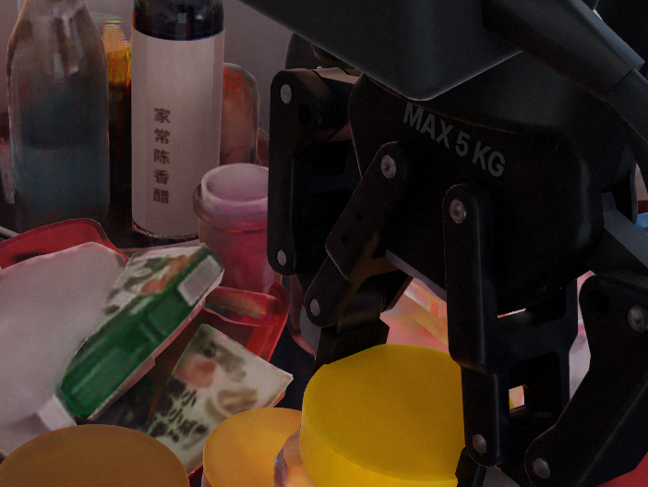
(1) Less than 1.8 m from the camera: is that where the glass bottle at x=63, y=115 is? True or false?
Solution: True.
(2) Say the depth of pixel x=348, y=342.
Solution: 0.315 m.
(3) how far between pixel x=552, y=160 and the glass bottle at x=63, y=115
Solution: 0.558 m.
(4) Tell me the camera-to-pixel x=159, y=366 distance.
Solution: 0.690 m.
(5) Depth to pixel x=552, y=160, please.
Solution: 0.237 m.
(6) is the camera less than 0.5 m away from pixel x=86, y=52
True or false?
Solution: False.
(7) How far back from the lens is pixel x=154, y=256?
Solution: 0.621 m.
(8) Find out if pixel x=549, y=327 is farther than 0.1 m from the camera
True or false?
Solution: True.
